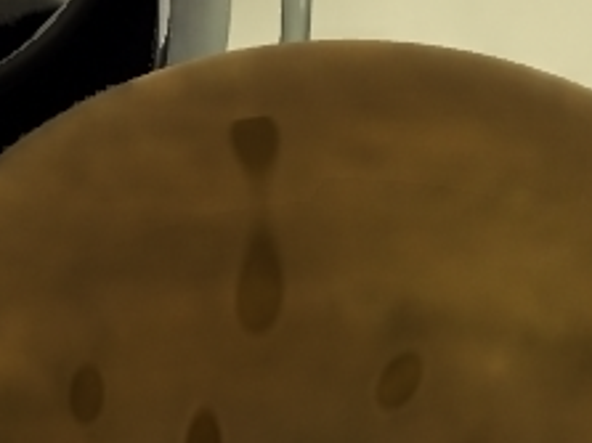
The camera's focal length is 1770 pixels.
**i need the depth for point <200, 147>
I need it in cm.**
I'd estimate 9.2 cm.

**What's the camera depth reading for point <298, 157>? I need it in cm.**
The depth is 9.0 cm.

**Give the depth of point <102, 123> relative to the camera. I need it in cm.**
Its depth is about 9.6 cm.

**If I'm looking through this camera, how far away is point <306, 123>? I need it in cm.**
Maybe 9.1 cm.

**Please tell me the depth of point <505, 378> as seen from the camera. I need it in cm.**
I'd say 8.8 cm.

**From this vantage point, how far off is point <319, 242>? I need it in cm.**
Depth: 8.9 cm.

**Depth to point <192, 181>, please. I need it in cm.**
9.1 cm or so.

